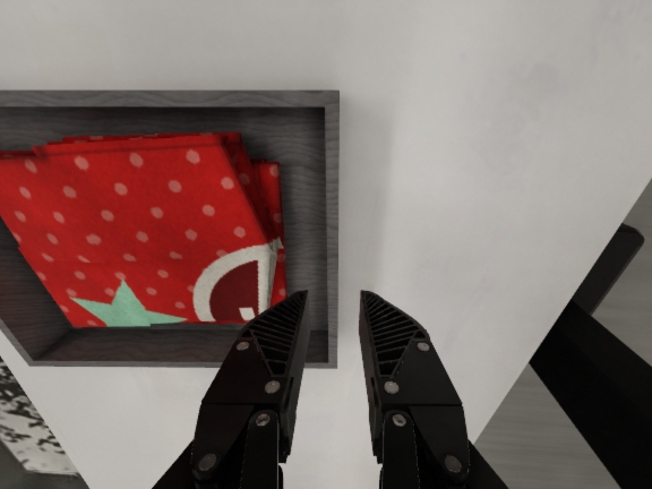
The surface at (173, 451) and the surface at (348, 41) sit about 55.0 cm from each other.
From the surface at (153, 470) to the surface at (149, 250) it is 44.4 cm.
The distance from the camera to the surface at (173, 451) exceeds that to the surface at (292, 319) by 28.6 cm.
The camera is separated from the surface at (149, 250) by 20.9 cm.
